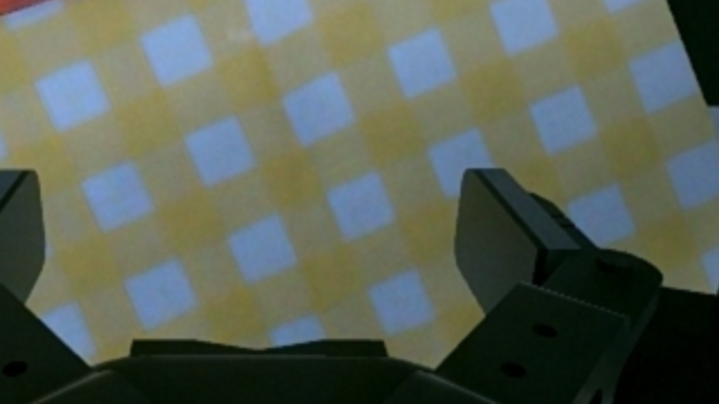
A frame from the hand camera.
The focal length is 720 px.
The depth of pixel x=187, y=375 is 80 millimetres.
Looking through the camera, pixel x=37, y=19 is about 320 millimetres away.
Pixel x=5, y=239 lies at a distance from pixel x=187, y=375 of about 57 millimetres.
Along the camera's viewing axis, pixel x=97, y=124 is 333 millimetres out.
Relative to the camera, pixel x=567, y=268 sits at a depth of 109 millimetres.
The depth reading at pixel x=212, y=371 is 81 millimetres.
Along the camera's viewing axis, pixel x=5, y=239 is 116 millimetres out.
